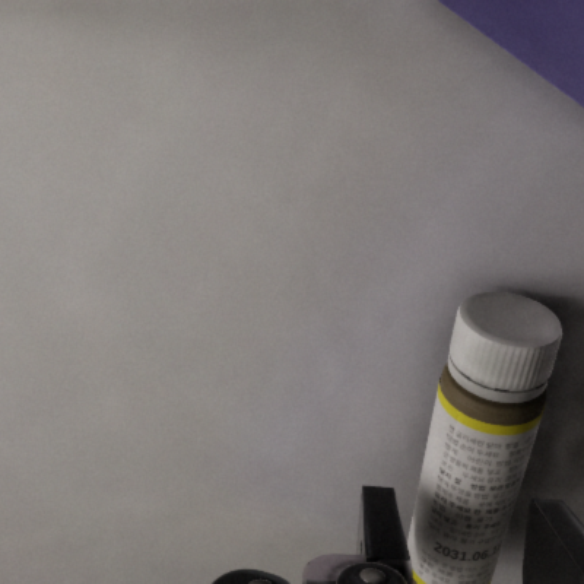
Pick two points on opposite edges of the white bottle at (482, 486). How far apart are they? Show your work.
Real size ≈ 2.1 cm
Opposite edges: (422, 470), (516, 496)
Size in pixels = sqrt((516 - 422)^2 + (496 - 470)^2) = 98 px
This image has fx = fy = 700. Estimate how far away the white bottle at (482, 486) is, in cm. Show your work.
Depth = focal length * real size / size in pixels = 700 * 2.1 / 98 = 15.0 cm
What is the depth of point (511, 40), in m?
0.12
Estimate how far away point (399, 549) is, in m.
0.13
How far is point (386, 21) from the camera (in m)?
0.12
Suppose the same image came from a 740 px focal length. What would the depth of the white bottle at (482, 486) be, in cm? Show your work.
Depth = focal length * real size / size in pixels = 740 * 2.1 / 98 = 15.9 cm
